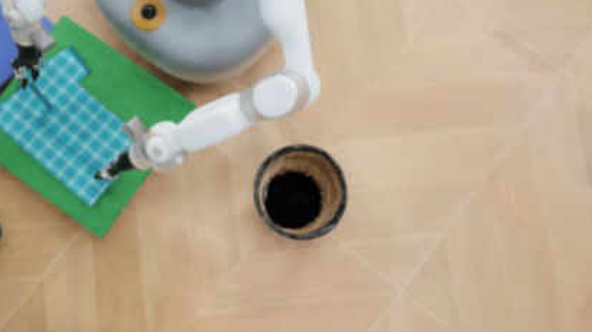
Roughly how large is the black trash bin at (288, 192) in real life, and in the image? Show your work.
Physical size: about 23.5 cm
Opposite edges: (301, 144), (301, 239)
Size in the image = 239 - 144 = 95 px
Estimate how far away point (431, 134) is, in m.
2.020
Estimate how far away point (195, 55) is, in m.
1.830
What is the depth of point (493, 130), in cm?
201.5
